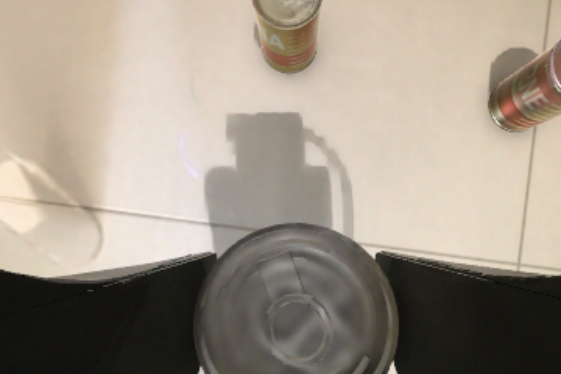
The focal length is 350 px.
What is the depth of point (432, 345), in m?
0.073
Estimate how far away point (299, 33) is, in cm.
27.0
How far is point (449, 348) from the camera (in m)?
0.066
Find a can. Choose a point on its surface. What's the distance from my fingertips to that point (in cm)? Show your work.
Where the fingertips would meet: at (295, 247), depth: about 11.4 cm
Can: at (535, 86), depth: about 27.1 cm
Ahead = object depth - fingertip depth = 27.1 - 11.4 = 15.7 cm
Right of the fingertips: about 18.8 cm
Down from the fingertips: about -11.3 cm
Straight-line distance = sqrt(ahead^2 + right^2 + down^2) = sqrt(15.7^2 + 18.8^2 + (-11.3)^2) = 27.0 cm
